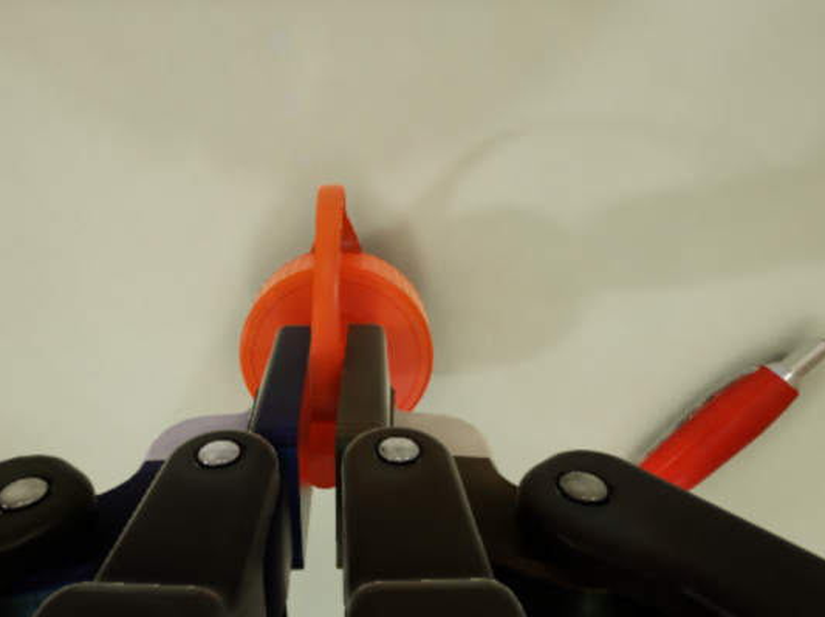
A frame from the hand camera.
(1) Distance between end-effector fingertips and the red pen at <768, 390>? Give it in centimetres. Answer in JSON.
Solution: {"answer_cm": 10.9}
